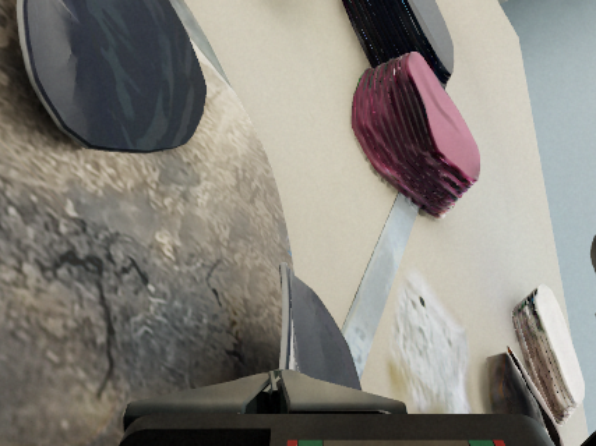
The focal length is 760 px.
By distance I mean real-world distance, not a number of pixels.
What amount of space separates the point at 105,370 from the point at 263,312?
0.095 metres

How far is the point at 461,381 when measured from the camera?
514mm

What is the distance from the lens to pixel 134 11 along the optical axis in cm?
30.8

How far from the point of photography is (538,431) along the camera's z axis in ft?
0.395

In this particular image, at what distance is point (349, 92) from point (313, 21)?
0.178 feet

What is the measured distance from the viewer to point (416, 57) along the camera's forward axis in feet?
1.797

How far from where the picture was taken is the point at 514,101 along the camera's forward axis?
102.7 centimetres

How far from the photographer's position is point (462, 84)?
814mm

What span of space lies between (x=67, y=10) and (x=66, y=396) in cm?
13.7

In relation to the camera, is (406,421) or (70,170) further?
(70,170)

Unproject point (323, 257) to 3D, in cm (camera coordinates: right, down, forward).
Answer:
(1.4, 1.9, 41.0)

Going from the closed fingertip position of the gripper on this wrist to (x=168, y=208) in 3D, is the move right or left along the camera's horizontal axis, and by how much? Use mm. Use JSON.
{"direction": "left", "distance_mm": 45}

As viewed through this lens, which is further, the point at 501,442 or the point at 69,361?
the point at 69,361

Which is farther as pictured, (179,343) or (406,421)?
(179,343)

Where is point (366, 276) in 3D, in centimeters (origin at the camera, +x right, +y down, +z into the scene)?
(4.0, 3.1, 44.4)

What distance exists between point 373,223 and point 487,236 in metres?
0.243

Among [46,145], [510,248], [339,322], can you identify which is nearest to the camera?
[46,145]

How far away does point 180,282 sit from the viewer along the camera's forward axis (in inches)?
11.06

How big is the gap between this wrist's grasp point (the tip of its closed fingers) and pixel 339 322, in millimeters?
197

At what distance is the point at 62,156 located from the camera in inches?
9.92

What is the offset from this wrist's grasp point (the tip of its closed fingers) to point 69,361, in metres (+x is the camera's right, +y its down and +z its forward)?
(-0.063, -0.007, 0.019)

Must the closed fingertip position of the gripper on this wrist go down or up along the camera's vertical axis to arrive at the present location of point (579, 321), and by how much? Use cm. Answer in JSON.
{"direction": "down", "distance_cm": 20.3}

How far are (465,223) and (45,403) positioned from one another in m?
0.487

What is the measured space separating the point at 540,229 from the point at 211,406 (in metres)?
0.814

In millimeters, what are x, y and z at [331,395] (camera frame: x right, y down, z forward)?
(6, 32, 140)

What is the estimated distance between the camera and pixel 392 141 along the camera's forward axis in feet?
1.676

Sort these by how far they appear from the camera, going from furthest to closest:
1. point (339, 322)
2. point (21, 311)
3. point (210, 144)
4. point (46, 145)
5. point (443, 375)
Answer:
1. point (443, 375)
2. point (339, 322)
3. point (210, 144)
4. point (46, 145)
5. point (21, 311)
